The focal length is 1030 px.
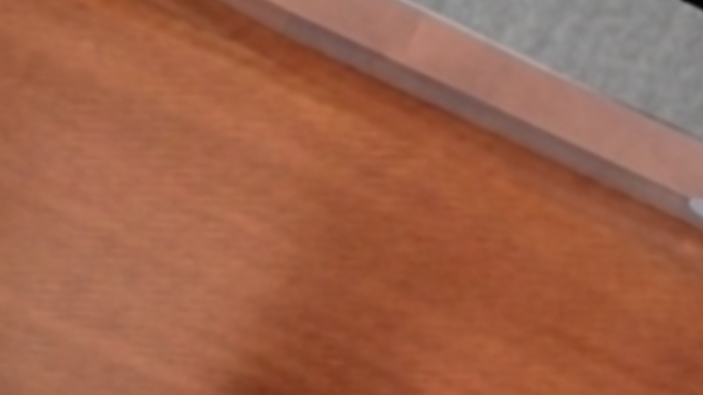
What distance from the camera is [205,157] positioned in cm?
15.9

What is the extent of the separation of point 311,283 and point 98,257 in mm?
34

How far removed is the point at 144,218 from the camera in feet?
0.533

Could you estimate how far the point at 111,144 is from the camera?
0.525 ft

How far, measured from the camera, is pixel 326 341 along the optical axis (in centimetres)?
16.5

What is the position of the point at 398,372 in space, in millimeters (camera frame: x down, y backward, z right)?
(28, -165, 8)

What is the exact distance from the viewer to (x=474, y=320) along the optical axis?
161mm

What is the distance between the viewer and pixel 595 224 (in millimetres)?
155

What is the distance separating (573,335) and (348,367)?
0.037 meters

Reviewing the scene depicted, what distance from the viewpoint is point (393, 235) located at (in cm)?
15.9

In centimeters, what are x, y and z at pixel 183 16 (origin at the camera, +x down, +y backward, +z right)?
(-2.6, -15.5, -2.4)

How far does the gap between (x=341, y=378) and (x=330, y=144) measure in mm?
39

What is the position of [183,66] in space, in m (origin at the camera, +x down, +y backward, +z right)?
(-0.019, -0.156, -0.025)

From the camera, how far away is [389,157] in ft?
0.511

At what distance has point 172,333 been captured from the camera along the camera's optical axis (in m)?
0.167
